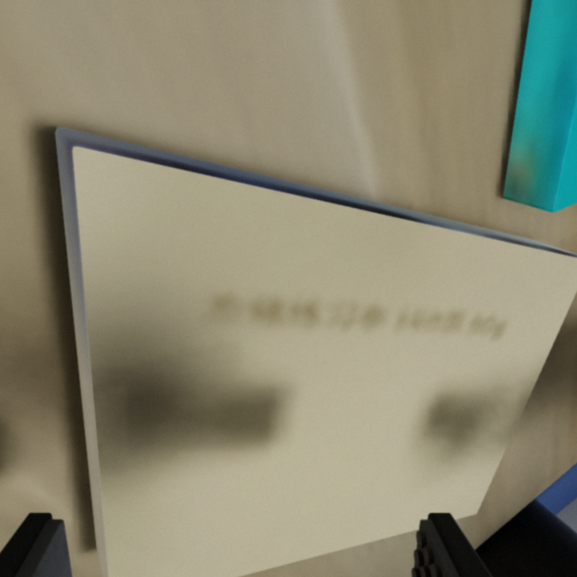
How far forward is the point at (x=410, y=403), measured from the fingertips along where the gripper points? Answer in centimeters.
5.5 cm
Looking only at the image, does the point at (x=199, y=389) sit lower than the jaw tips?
no
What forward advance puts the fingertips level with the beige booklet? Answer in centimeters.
3.4 cm
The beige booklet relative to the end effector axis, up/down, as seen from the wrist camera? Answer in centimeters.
up by 0.4 cm
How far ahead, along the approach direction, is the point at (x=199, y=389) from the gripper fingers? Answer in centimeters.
1.5 cm
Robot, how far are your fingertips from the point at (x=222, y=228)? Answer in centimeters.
6.7 cm
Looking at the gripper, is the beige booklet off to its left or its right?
right
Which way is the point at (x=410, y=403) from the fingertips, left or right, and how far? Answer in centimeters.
right by 5.8 cm
